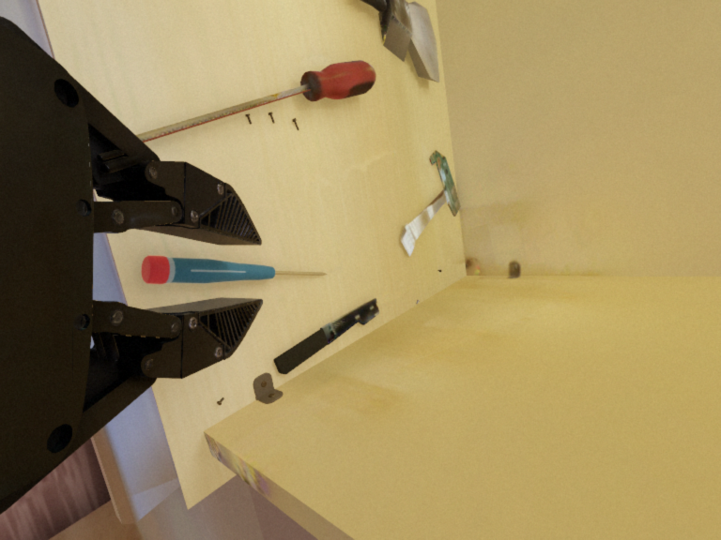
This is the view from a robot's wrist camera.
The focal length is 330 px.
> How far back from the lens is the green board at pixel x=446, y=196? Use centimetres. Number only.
45.3
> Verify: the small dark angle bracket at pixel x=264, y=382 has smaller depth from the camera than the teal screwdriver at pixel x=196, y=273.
No
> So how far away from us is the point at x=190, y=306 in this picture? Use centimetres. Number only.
15.2
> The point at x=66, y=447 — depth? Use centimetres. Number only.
6.5
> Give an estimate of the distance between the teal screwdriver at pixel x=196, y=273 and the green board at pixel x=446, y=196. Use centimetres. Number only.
35.5
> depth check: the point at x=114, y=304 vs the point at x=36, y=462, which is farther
point at x=114, y=304
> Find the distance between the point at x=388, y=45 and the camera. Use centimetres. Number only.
35.2
